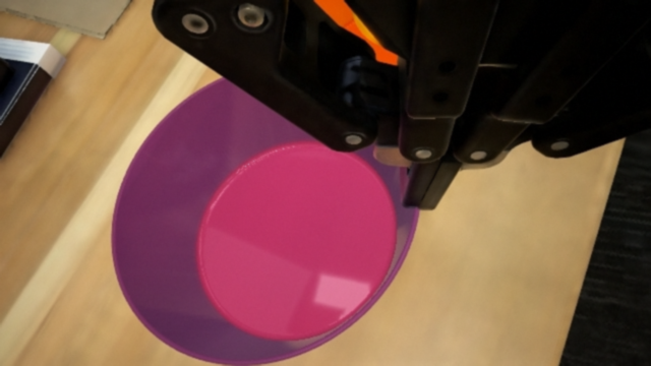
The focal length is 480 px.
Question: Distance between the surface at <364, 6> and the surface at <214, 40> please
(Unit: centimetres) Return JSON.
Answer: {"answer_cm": 2.7}

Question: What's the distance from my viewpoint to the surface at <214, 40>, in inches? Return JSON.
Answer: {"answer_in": 3.4}

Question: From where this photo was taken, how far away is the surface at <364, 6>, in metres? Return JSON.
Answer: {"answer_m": 0.082}

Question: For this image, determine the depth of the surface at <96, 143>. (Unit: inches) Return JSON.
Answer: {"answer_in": 13.2}

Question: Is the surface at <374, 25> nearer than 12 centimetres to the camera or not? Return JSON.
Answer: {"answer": true}

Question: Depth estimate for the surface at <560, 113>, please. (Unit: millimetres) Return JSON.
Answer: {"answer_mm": 114}

